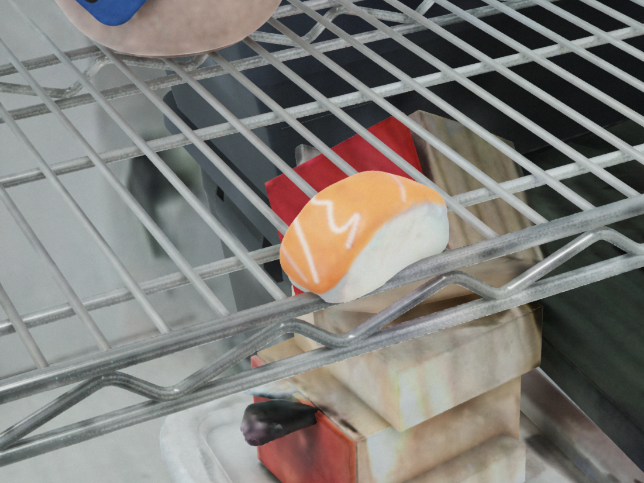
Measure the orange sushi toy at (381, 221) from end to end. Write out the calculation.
Physical size ≈ 5.7 cm
Endpoints: (286, 274), (435, 191)
Apparent size = sqrt((435 - 286)^2 + (274 - 191)^2) = 171 px
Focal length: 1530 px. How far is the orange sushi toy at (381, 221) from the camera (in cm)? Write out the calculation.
Distance = focal length * physical size / apparent size = 1530 * 5.7 / 171 = 51.0 cm
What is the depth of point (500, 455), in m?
1.05
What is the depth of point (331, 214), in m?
0.49
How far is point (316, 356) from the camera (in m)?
0.50
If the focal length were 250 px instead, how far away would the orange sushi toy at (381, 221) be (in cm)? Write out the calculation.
Distance = focal length * physical size / apparent size = 250 * 5.7 / 171 = 8.3 cm
